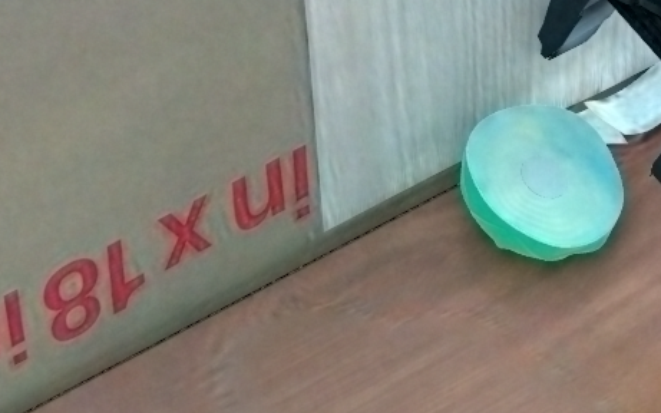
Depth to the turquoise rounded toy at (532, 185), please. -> Somewhere near 1.27 meters.
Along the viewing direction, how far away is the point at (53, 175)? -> 1.19 meters or so.
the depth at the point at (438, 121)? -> Around 1.29 meters.
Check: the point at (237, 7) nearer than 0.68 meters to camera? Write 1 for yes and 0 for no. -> 0
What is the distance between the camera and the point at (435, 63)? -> Estimated at 1.28 meters.
